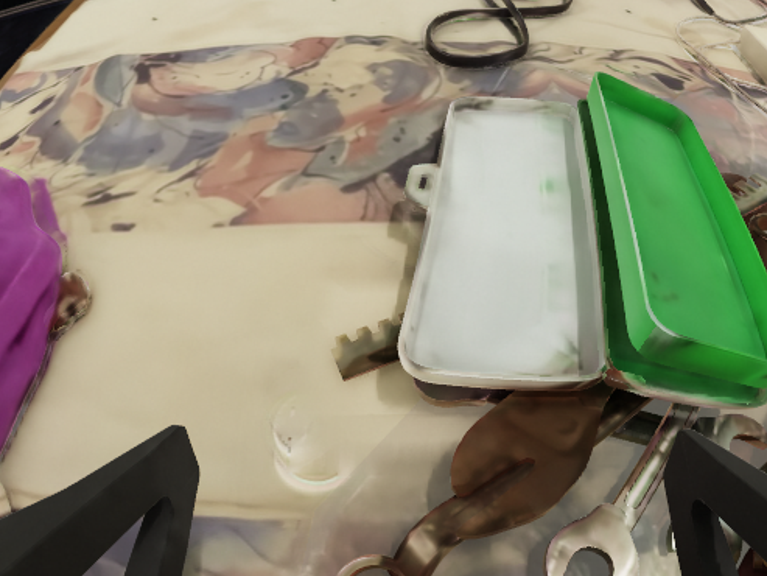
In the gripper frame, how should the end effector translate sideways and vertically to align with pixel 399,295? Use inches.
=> Left: 0.6 inches, down: 1.7 inches
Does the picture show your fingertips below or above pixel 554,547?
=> Above
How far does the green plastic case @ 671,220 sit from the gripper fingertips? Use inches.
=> Approx. 7.3 inches
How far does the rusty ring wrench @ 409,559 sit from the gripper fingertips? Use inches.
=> Approx. 3.3 inches
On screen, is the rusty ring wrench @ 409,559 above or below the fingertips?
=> Below
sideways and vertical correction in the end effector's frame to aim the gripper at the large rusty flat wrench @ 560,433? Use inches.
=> Right: 1.7 inches, down: 2.2 inches
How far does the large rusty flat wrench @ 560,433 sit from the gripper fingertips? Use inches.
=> Approx. 3.7 inches
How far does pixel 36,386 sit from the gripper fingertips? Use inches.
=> Approx. 8.7 inches
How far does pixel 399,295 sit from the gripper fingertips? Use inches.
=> Approx. 6.0 inches
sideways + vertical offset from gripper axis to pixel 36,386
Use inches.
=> Left: 7.5 inches, down: 2.4 inches
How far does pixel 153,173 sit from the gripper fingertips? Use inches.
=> Approx. 11.2 inches
